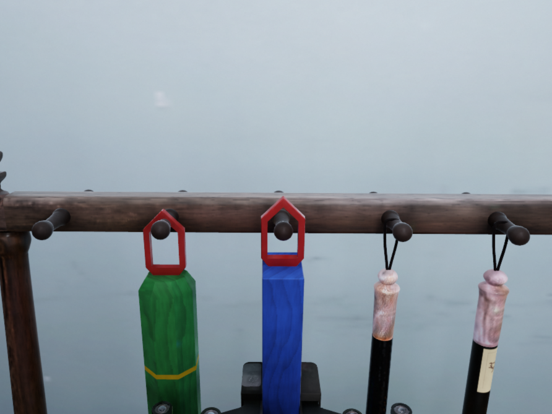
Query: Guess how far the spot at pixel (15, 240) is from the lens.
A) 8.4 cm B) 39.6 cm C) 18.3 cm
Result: C)
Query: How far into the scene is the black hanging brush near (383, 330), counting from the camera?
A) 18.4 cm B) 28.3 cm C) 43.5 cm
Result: A)
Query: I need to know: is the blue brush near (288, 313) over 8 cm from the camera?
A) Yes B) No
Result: A)
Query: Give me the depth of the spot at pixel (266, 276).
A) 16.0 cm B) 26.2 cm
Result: A)
